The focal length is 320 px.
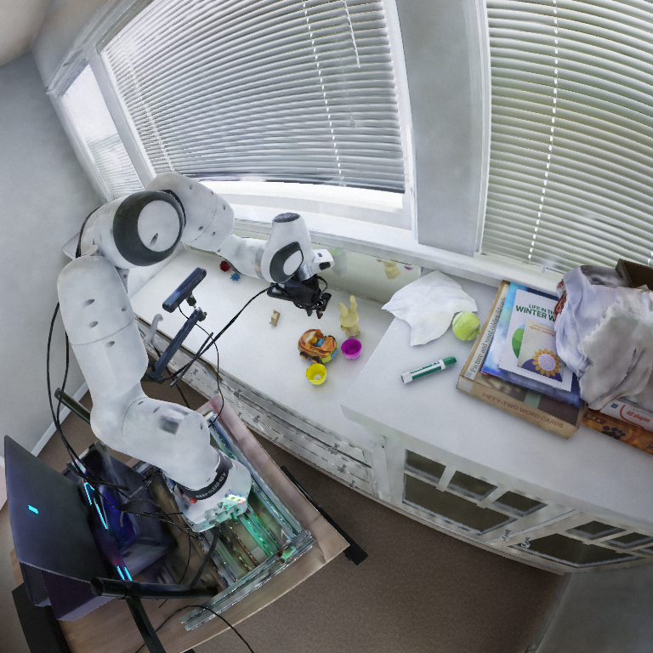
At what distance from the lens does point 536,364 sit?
0.514m

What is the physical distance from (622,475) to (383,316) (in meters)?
0.818

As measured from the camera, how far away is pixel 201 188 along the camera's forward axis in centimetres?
48.5

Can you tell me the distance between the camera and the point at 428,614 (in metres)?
0.985

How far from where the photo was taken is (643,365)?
0.332m

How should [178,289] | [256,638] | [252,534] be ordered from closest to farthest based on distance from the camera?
[252,534] < [178,289] < [256,638]

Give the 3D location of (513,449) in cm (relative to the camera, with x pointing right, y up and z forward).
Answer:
(33.4, -22.0, 48.5)

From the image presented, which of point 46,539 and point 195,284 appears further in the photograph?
point 195,284

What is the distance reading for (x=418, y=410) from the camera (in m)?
0.582

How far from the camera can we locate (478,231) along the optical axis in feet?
2.266

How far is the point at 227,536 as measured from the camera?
657 millimetres

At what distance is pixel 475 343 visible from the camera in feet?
1.937

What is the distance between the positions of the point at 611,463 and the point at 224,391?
1388 millimetres

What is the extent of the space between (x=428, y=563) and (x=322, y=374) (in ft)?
3.539

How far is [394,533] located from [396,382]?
109.7 centimetres

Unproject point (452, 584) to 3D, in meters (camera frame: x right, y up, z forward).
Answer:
(0.568, -1.160, 1.056)

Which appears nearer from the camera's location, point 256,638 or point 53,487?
point 53,487
